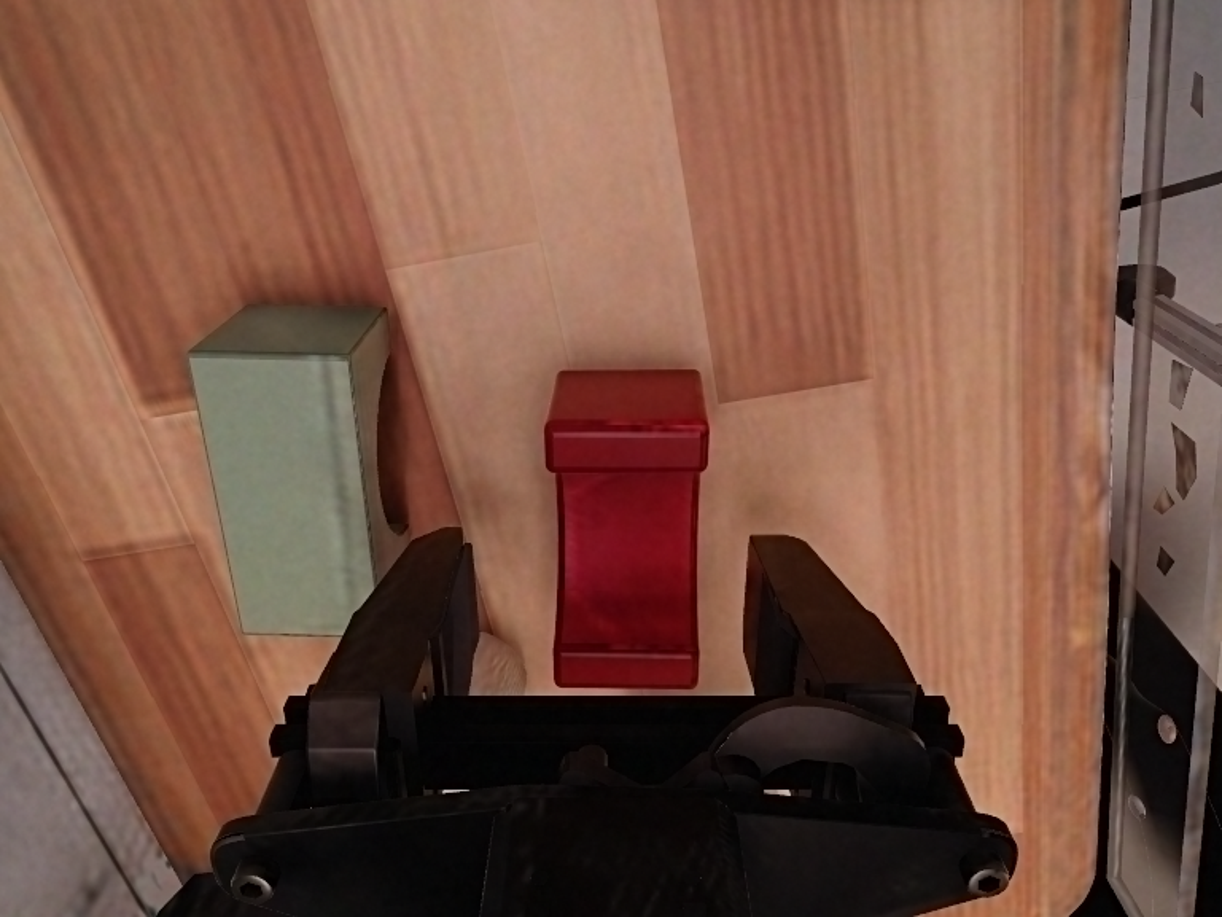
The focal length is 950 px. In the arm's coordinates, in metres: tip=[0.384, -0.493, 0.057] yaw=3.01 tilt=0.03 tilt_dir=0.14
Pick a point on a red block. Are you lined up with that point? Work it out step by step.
Red block: at (607, 508)
Going straight down, the gripper lands at: (614, 529)
Error right in the picture ≈ -0.001 m
Error up in the picture ≈ 0.005 m
Picture right, in the arm's axes = (cos(yaw), sin(yaw)) = (cos(3.01), sin(3.01)) = (-0.991, 0.131)
Picture up, in the arm's axes = (-sin(yaw), cos(yaw)) = (-0.131, -0.991)
Move = error right * picture right + error up * picture up = -0.001 * (-0.991, 0.131) + 0.005 * (-0.131, -0.991) = (0.000, -0.005) m
Target = tip + move = (0.384, -0.493) + (0.000, -0.005) = (0.384, -0.498) m
Distance to move = sqrt(0.000^2 + (-0.005)^2) = 0.005 m
Lined up (within 0.02 m)? 0.005 < 0.02, so yes
